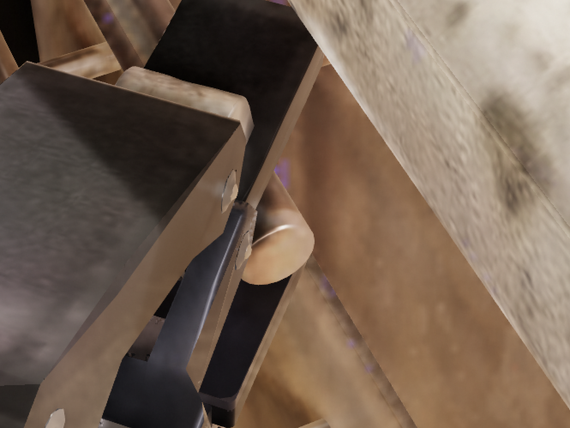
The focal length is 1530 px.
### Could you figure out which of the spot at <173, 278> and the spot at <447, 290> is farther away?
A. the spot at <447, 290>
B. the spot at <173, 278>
A.

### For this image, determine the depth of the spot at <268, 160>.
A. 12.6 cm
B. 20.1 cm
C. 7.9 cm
B.

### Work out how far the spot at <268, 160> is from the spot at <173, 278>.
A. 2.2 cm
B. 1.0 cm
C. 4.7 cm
C.

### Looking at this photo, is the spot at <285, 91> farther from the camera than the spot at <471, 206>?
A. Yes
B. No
A.

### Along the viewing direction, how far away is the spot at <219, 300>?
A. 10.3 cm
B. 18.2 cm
B.

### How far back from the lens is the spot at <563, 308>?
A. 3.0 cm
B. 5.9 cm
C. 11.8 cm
C.

